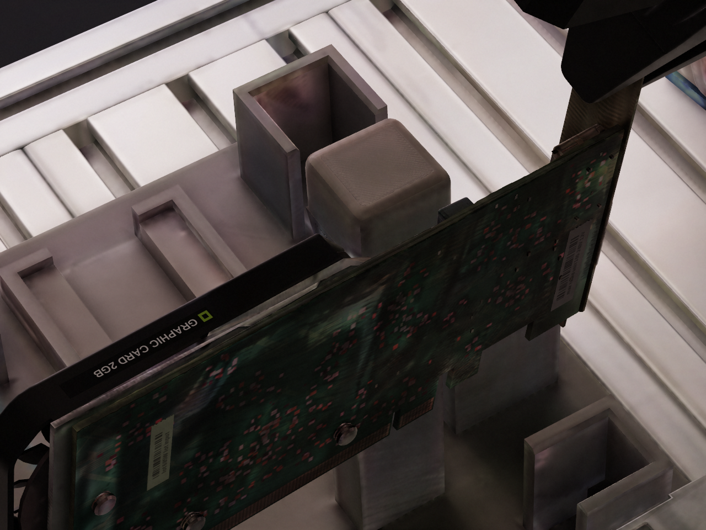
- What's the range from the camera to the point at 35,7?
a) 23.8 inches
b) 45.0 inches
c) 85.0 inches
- c
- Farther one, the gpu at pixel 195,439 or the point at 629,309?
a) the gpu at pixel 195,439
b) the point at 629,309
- b
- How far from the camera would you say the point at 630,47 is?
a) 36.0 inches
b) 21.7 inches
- b
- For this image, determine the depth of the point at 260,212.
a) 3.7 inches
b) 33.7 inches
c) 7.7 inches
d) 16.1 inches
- b
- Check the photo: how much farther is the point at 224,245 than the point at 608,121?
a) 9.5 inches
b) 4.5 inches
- a
